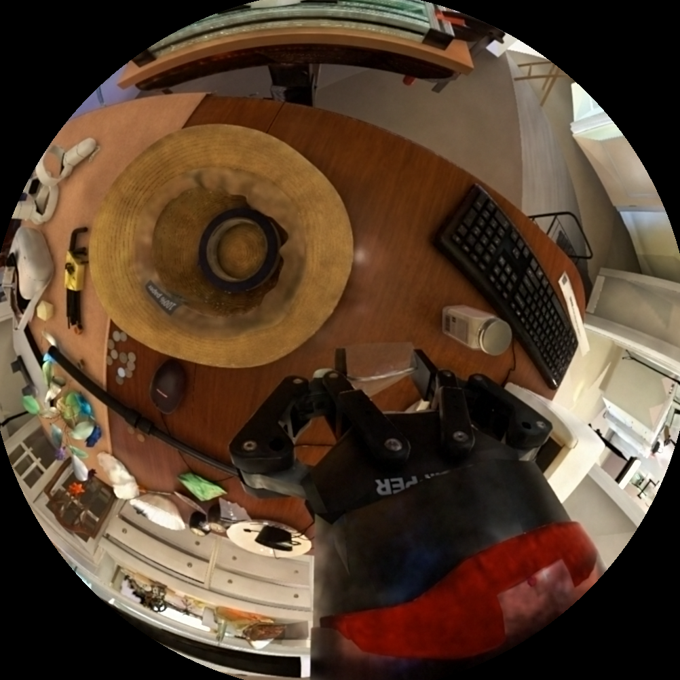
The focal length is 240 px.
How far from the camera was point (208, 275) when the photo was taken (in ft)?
0.89

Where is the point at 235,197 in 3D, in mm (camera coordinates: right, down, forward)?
(-134, -183, 253)

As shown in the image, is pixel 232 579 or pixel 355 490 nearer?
pixel 355 490

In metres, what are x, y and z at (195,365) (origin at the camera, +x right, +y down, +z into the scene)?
(-0.228, 0.040, 0.335)

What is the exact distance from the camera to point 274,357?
280mm

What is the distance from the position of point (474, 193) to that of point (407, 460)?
1.239 ft

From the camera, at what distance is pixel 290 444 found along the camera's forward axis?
7.7cm

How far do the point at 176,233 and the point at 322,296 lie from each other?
22.5 centimetres

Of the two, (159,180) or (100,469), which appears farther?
(100,469)

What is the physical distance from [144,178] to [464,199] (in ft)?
1.34

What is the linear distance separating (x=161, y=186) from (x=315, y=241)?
0.619 ft

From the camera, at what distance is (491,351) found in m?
0.24

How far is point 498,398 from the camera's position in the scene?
10.2cm

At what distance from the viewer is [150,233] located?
7.89 inches

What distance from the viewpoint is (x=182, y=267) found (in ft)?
0.91

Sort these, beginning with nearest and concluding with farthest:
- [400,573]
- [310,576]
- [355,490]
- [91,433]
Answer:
[400,573]
[355,490]
[91,433]
[310,576]

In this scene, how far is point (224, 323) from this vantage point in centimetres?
22.2
